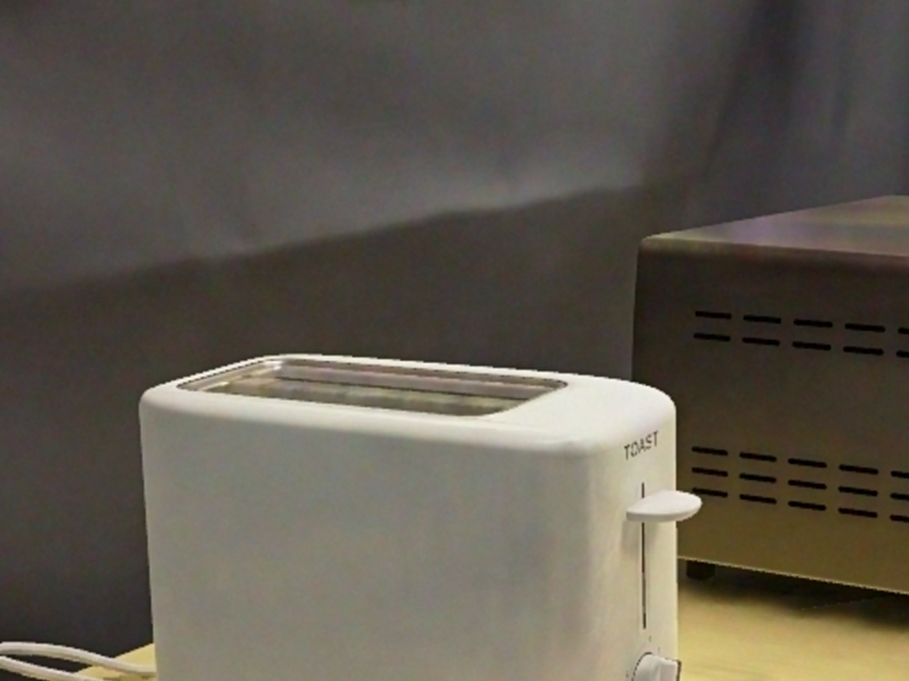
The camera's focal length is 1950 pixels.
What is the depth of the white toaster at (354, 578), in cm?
84.6
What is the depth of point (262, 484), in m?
0.810
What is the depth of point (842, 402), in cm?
103.1
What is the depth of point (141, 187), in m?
1.097
